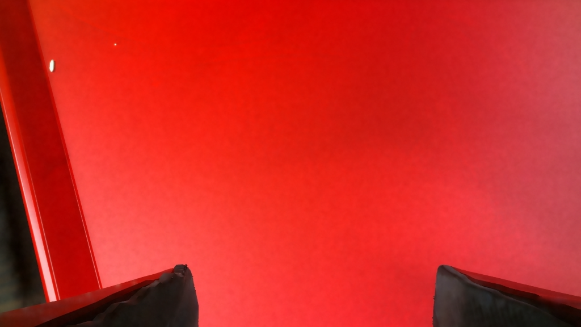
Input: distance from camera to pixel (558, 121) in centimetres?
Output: 20.8 centimetres
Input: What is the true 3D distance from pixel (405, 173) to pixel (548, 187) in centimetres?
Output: 6.4 centimetres
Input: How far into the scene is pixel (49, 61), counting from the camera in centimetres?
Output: 20.7 centimetres
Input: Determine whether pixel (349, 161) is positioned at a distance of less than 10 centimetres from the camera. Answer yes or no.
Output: no
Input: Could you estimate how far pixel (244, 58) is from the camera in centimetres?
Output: 21.0 centimetres
